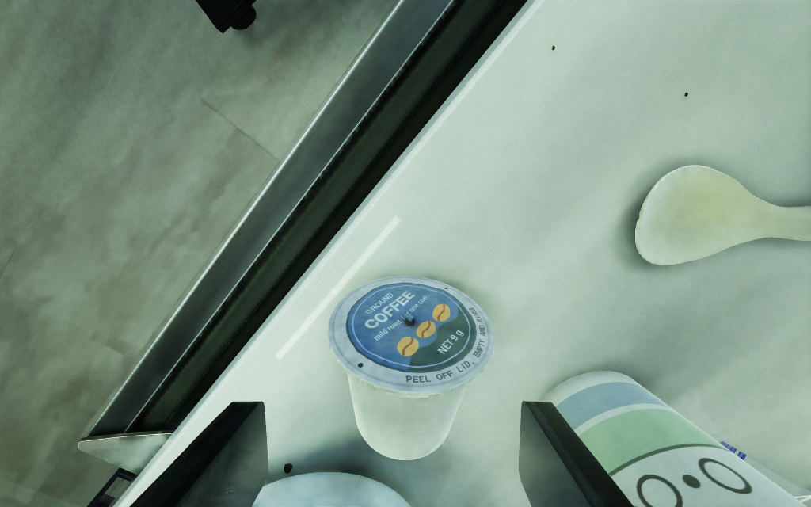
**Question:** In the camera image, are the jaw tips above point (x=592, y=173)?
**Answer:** no

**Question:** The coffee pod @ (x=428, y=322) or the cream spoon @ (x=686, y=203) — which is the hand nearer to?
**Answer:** the coffee pod

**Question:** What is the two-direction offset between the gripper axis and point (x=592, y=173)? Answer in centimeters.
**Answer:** right: 7.2 centimeters and up: 7.1 centimeters

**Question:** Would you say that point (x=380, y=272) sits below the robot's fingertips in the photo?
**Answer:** no

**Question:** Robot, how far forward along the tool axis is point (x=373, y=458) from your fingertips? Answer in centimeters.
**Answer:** 5.8 centimeters

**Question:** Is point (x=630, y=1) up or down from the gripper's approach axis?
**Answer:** up

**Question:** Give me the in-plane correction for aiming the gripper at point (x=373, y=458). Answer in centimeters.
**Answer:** left: 1.2 centimeters and down: 6.2 centimeters

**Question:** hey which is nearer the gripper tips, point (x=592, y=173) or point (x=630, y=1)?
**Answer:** point (x=592, y=173)

